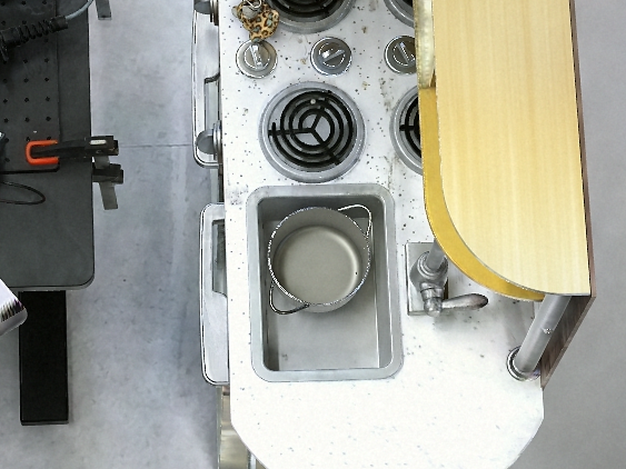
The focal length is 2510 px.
What depth would a depth sensor at the camera report for the stove knob located at (259, 60), in centimeters?

about 319cm

Verify: the point at (135, 335) has smaller depth from the camera than the leopard print plush toy located at (262, 21). Write 1 for yes and 0 for no.

0

Tell me the distance from the camera to the tap lever located at (477, 302). Use centimeters.

about 306cm

Depth check: which is nearer the camera, the silver pot located at (324, 262) or the point at (96, 46)?

the silver pot located at (324, 262)

